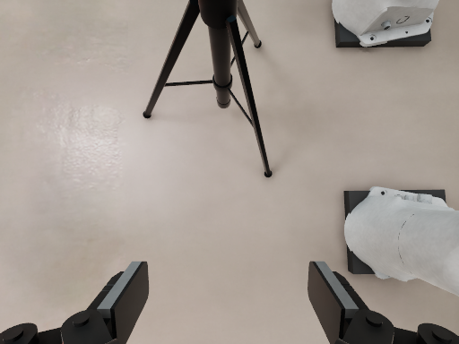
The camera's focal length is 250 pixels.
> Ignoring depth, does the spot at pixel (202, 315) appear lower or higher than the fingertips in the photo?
lower
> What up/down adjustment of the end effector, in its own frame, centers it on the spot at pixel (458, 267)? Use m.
down by 0.079 meters
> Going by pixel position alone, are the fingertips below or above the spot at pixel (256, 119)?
below
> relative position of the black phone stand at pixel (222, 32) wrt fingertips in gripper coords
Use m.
left by 0.007 meters / up by 0.180 meters / forward by 0.161 meters
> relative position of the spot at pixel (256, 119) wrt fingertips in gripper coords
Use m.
right by 0.041 meters / up by 0.092 meters / forward by 0.244 meters
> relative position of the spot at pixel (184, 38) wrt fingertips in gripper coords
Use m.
left by 0.051 meters / up by 0.181 meters / forward by 0.179 meters
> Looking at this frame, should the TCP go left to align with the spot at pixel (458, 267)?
no
